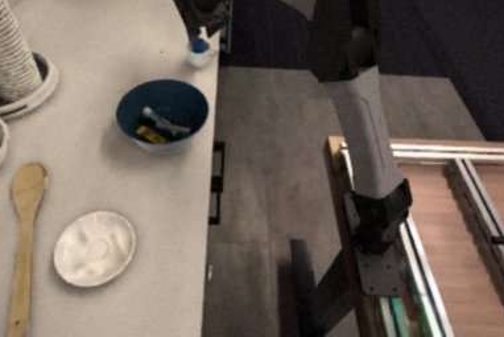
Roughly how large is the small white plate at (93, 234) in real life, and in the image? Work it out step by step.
Physical size ≈ 12.3 cm
Edges: (54, 249), (134, 249)
Size in the image = 134 - 54 = 80 px
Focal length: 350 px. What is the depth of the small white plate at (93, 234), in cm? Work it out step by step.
Depth = focal length * physical size / size in the image = 350 * 12.3 / 80 = 53.8 cm
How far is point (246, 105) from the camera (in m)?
2.023
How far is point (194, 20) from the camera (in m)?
0.733
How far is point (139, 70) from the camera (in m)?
0.851
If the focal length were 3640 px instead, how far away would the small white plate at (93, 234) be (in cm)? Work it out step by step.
Depth = focal length * physical size / size in the image = 3640 * 12.3 / 80 = 559.6 cm
